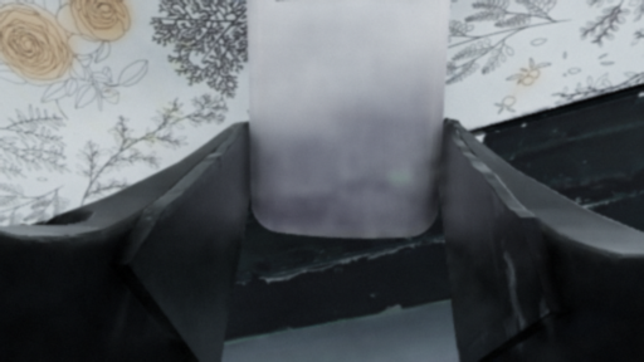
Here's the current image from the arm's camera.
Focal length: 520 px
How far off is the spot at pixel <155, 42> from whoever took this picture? 240 millimeters
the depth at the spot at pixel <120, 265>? 73 millimeters
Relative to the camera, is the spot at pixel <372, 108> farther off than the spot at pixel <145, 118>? no
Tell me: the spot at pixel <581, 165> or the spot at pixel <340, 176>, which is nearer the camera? the spot at pixel <340, 176>
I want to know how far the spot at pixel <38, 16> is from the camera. 236 millimeters
